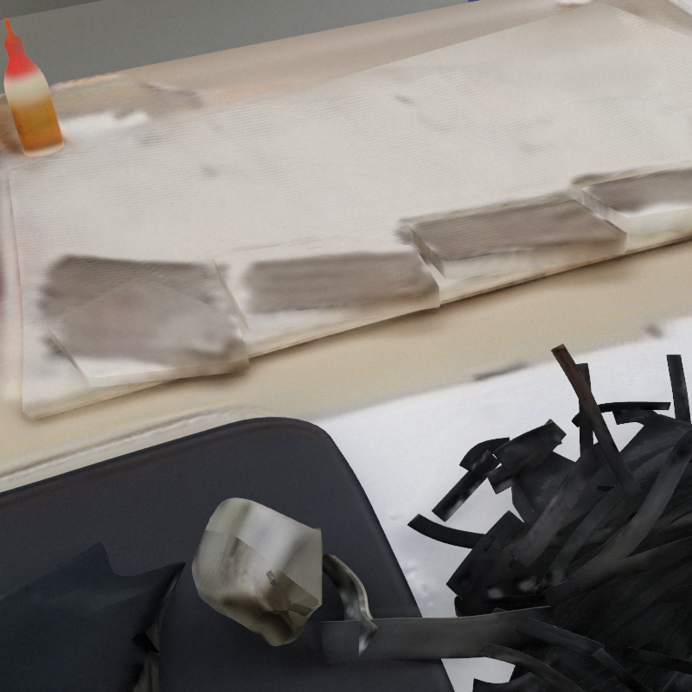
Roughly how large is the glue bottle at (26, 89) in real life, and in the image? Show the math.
Real size ≈ 16.0 cm
Edge pixels: (6, 18), (45, 155)
Apparent size = sqrt((45 - 6)^2 + (155 - 18)^2) = 142 px
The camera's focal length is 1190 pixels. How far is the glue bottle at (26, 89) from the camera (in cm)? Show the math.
Depth = focal length * real size / apparent size = 1190 * 16.0 / 142 = 134.1 cm
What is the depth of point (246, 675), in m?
0.608
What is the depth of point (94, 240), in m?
1.168
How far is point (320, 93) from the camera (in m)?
1.444
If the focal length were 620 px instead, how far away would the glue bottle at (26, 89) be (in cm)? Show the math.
Depth = focal length * real size / apparent size = 620 * 16.0 / 142 = 69.9 cm
